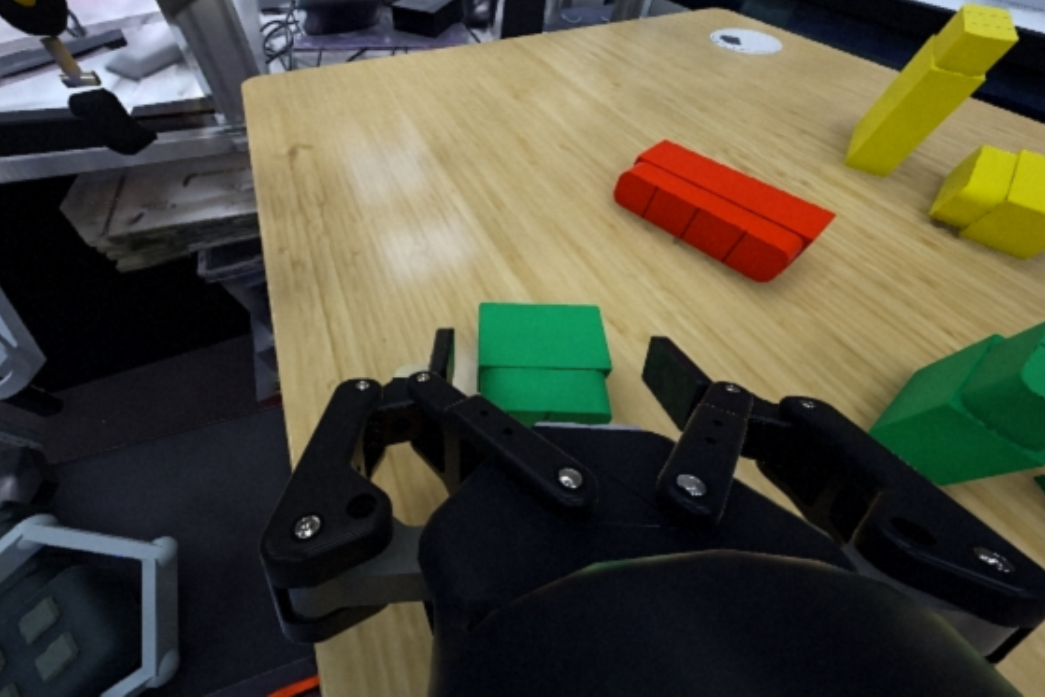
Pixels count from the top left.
* **3D dist the red block seen at x=776, y=217 to the yellow block seen at x=1030, y=219:** 18 cm.
* **the red block seen at x=776, y=217 est. width:** 7 cm.
